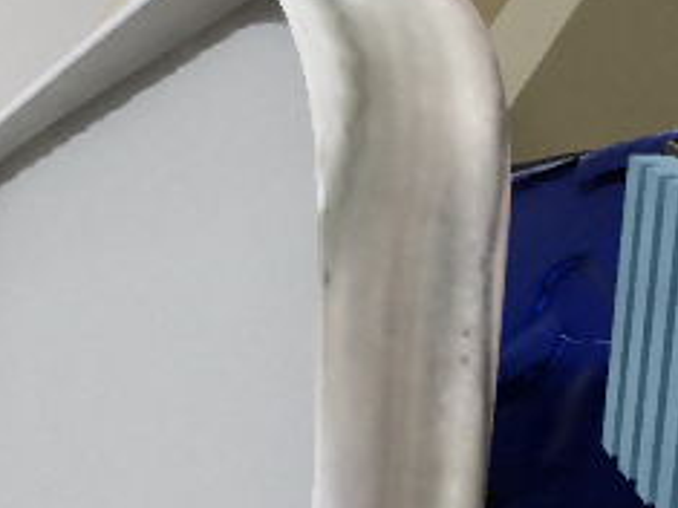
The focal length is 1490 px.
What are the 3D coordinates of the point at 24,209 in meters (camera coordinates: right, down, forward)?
(-0.058, -0.008, 0.270)

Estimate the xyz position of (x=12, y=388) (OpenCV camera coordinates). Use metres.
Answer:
(-0.060, 0.025, 0.271)

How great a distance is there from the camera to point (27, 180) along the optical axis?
0.883 feet

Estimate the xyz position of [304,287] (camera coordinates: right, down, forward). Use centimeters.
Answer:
(-0.4, 0.4, 16.5)

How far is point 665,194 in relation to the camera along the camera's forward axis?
0.103 metres

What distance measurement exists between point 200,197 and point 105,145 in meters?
0.042

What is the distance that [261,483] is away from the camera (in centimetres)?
17.3

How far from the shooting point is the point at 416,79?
0.505ft

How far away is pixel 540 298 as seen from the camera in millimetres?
307

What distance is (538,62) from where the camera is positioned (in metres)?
1.832

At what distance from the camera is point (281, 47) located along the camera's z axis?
17.4cm

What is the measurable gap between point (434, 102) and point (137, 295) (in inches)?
2.89

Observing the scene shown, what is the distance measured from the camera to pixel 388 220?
0.148m

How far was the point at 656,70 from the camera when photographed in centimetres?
188.9
